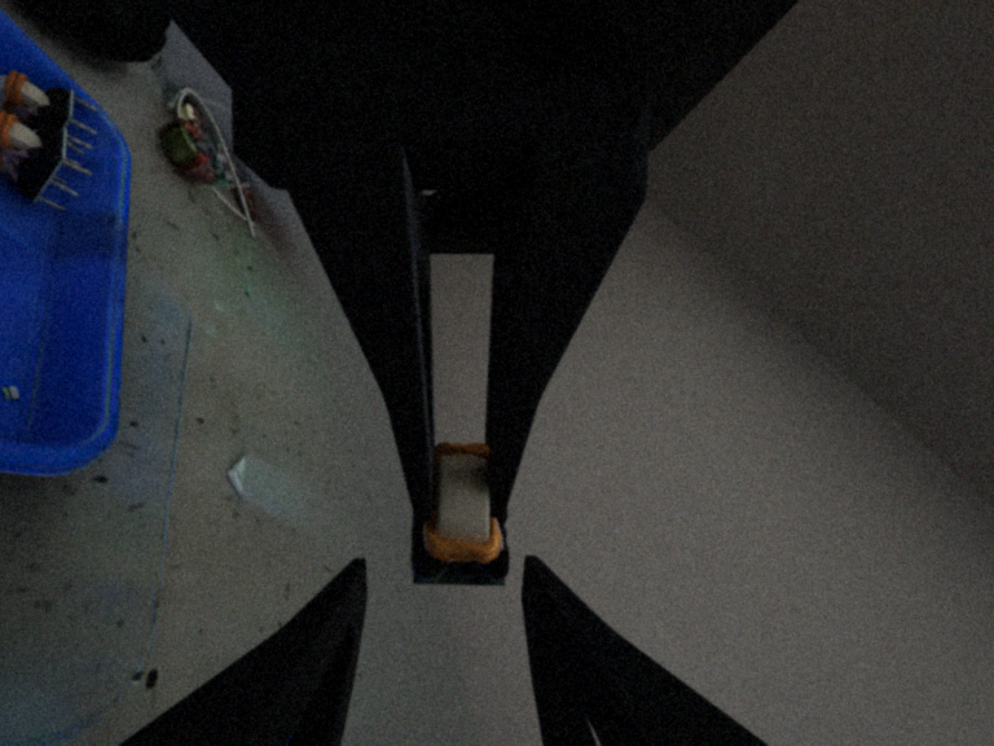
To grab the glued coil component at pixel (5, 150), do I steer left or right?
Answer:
left
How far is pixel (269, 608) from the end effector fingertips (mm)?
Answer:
241
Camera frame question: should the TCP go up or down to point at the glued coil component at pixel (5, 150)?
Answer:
up
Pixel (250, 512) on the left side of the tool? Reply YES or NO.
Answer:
YES
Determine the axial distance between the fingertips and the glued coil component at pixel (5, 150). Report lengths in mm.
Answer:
134
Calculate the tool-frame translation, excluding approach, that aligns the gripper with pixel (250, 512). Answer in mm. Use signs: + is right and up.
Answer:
-148, -104
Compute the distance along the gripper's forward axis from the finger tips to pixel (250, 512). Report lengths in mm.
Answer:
168
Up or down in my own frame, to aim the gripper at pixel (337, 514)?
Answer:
down
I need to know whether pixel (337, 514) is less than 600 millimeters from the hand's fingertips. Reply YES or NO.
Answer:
YES
